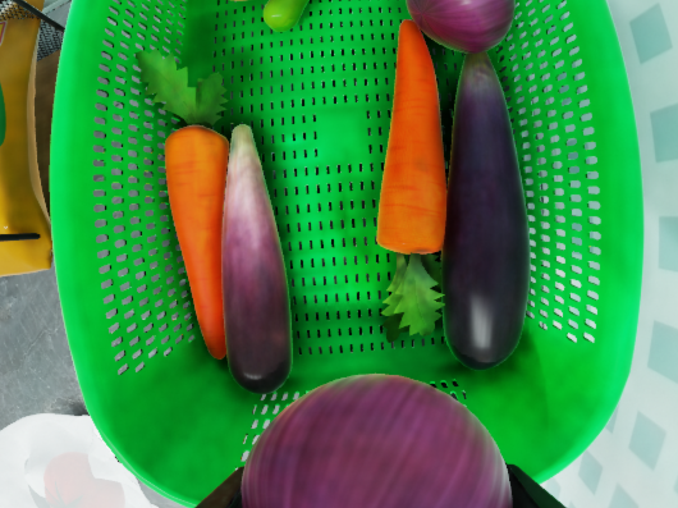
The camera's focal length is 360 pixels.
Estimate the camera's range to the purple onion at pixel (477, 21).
15.2 centimeters
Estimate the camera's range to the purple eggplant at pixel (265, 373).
18.7 centimeters
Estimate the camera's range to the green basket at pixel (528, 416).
15.9 centimeters
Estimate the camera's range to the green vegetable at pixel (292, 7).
18.7 centimeters
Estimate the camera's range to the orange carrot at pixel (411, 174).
18.0 centimeters
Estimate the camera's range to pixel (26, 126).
16.8 centimeters
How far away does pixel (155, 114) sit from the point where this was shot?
18.0 centimeters
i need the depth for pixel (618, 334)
12.3 centimeters
